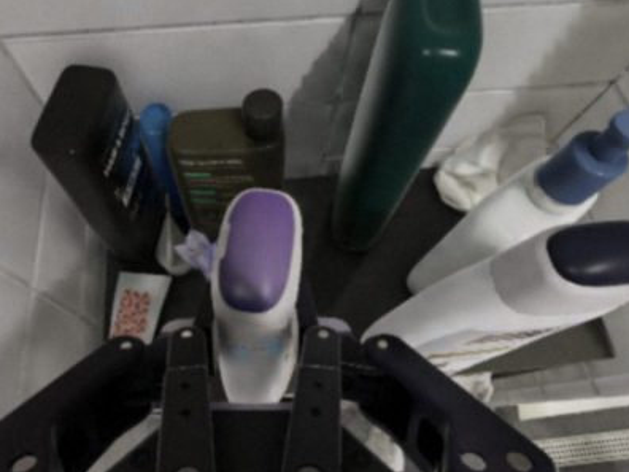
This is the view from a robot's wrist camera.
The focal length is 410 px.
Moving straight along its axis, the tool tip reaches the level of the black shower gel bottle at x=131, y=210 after 14cm.
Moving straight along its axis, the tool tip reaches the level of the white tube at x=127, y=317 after 13cm.
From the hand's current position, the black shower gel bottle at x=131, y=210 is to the left.
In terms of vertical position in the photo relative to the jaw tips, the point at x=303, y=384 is further down.
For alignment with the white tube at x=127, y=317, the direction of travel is left.
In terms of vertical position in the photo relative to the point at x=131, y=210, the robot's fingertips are further down.
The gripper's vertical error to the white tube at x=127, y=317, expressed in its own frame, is 9cm down.
